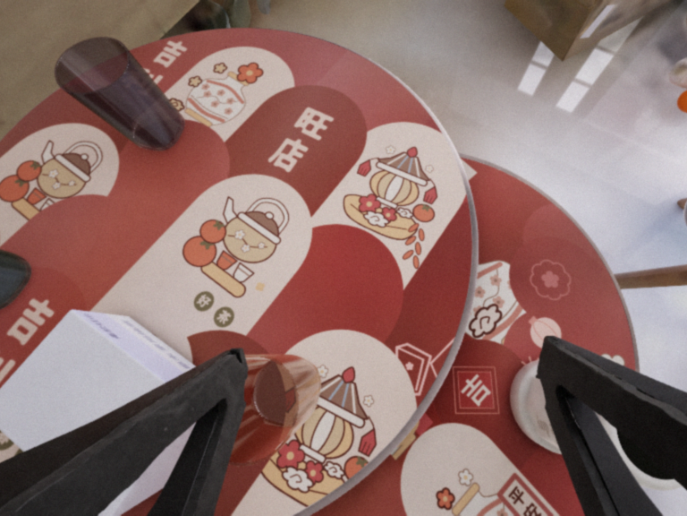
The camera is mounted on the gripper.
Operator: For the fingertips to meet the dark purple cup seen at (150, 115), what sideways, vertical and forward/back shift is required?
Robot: 250mm to the left, 63mm up, 284mm forward
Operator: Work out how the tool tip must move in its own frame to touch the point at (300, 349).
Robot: 84mm to the left, 144mm down, 158mm forward
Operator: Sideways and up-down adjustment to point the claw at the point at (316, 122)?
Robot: 85mm to the left, 54mm up
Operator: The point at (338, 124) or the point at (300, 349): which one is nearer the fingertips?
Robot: the point at (300, 349)
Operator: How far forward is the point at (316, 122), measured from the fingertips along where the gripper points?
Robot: ~340mm
